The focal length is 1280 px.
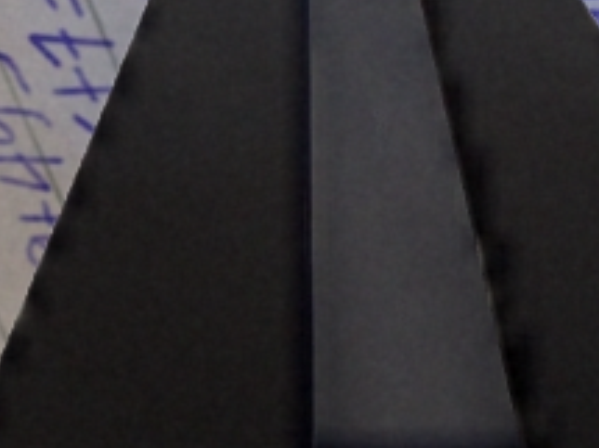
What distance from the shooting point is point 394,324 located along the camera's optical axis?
35 mm

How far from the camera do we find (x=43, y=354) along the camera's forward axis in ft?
0.108

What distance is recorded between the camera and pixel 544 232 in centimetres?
3.7

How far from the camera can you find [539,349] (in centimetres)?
3.3

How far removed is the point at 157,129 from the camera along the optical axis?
0.044 metres

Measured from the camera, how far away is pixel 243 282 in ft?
0.117

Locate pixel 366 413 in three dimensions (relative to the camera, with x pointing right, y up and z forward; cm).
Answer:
(0.2, -0.5, 3.2)

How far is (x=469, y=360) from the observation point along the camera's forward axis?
0.034m

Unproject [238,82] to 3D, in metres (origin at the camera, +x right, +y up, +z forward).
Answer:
(-0.002, 0.005, 0.047)

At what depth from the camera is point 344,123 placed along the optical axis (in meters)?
0.046

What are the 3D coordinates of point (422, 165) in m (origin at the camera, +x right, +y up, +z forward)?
(0.004, 0.002, 0.043)

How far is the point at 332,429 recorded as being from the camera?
0.103 ft
